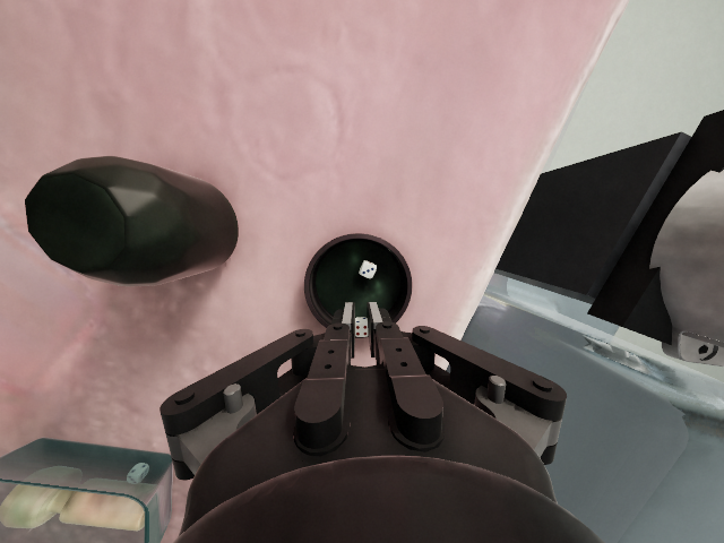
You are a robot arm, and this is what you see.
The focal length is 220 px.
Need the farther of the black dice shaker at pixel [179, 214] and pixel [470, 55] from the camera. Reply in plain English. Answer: It's pixel [470, 55].
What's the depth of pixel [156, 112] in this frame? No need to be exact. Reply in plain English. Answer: 6in, roughly.
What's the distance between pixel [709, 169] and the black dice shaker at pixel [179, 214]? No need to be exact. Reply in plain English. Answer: Around 14in, point to point.
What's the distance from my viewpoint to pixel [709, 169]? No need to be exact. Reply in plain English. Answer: 6in, roughly.
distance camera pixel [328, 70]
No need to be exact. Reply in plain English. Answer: The camera is 6in from pixel [328, 70].
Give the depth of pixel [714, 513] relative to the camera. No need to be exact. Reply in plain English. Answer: Roughly 8in from the viewpoint.
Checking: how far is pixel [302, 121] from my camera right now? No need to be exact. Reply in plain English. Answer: 6in from the camera.
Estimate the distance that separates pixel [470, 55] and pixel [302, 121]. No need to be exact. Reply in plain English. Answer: It's about 5in.
